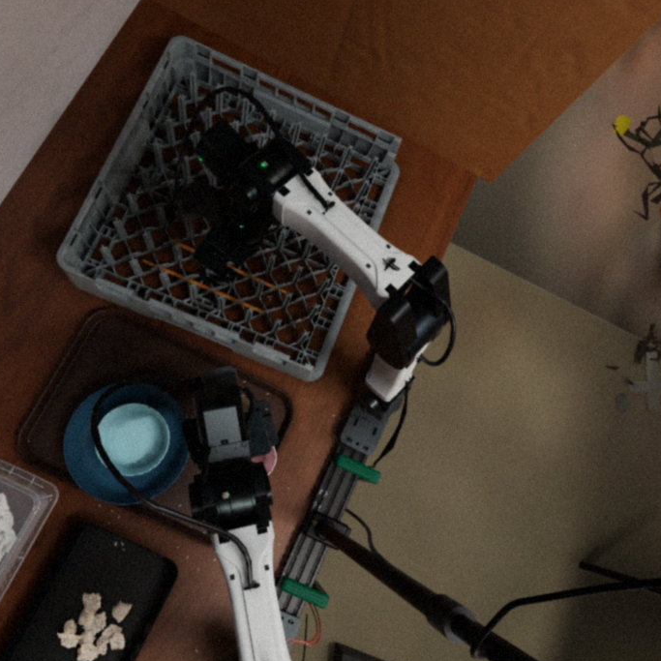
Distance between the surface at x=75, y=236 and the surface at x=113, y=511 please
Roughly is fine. Around 47 centimetres.
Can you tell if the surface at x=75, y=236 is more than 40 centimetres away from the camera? Yes.
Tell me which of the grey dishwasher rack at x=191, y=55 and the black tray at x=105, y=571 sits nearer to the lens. The black tray.
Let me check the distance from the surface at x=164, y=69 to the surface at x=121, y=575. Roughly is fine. Around 90 centimetres.
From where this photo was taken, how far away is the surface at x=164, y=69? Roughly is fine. Around 103 centimetres.
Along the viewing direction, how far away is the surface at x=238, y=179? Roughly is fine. Around 65 centimetres.
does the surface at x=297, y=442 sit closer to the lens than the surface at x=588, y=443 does Yes.
